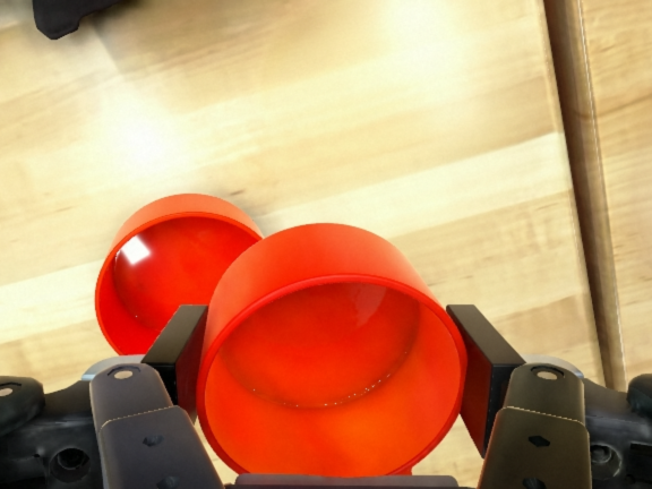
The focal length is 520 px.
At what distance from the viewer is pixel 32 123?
0.741 feet

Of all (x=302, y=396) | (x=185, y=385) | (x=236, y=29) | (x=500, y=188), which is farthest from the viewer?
(x=500, y=188)

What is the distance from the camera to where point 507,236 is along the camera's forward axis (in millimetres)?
248

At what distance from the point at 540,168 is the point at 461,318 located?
0.467 ft

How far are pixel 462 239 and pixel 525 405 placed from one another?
17.0cm

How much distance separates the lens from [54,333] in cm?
24.8

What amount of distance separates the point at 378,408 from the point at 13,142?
0.642 ft

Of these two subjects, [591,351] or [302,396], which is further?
[591,351]

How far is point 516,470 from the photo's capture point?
0.201ft

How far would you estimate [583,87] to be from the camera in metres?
0.236

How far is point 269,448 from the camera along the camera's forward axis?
136 millimetres

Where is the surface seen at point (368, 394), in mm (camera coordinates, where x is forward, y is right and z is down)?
(156, 13, 45)

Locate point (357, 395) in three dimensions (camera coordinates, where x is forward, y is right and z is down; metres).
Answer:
(0.158, 0.009, 0.046)

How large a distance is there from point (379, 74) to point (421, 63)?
0.061ft

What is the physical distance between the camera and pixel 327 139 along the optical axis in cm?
23.4

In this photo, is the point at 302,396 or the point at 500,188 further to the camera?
the point at 500,188

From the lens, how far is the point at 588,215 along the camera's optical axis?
0.257m

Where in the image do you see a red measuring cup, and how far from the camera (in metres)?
(342, 303), 0.145 metres
